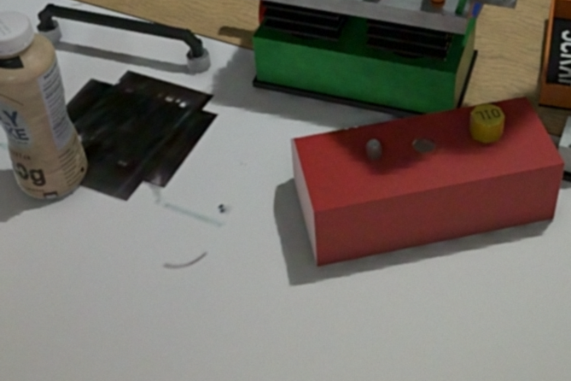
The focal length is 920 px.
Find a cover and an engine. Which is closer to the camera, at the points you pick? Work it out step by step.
Cover: at (361, 194), depth ≈ 73.7 cm
Engine: at (349, 24), depth ≈ 91.3 cm
Comparison: 73.7 < 91.3
Closer to the camera: cover
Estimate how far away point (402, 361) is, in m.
0.702
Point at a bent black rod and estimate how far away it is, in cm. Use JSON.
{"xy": [49, 29], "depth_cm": 100.2}
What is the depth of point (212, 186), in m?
0.844
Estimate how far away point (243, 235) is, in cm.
80.0
